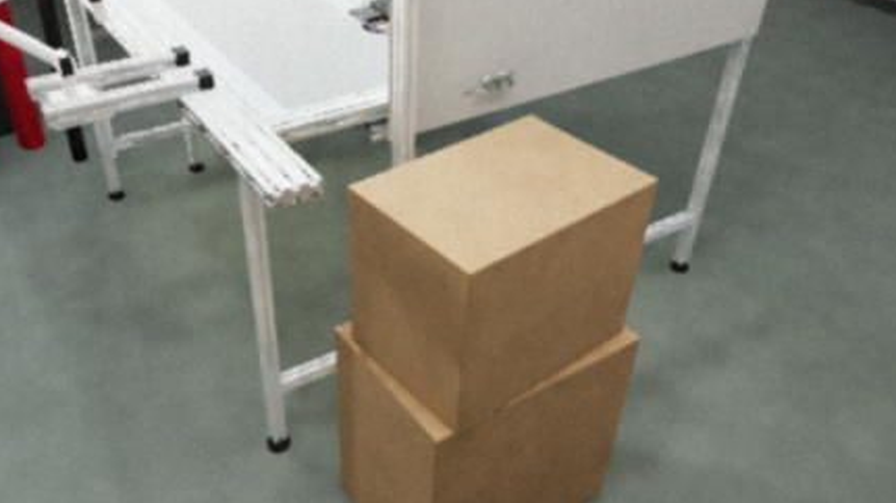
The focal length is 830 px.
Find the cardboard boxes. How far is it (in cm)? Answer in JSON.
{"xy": [485, 248], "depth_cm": 114.5}
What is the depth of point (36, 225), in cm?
253.5
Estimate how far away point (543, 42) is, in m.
1.605
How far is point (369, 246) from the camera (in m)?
1.287
